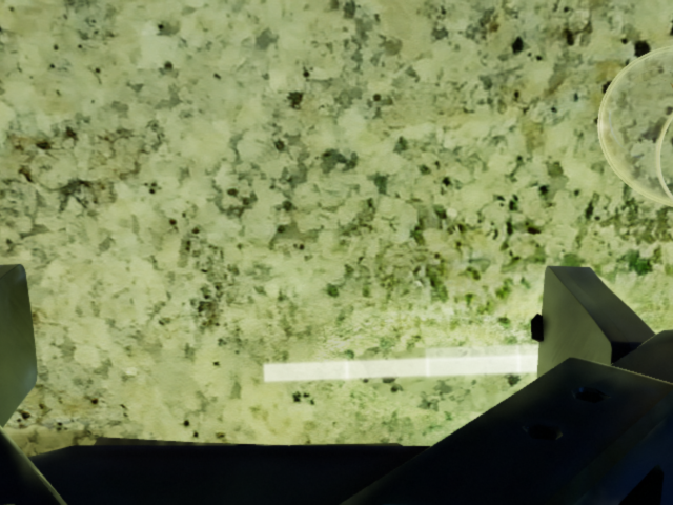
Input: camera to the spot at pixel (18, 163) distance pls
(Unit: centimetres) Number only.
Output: 48.5
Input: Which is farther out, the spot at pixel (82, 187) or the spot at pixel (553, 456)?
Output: spot at pixel (82, 187)
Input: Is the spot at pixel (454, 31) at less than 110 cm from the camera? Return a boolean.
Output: True
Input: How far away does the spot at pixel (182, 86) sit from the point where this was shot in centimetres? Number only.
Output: 47.1
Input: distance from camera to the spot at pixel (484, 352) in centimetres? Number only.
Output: 54.6
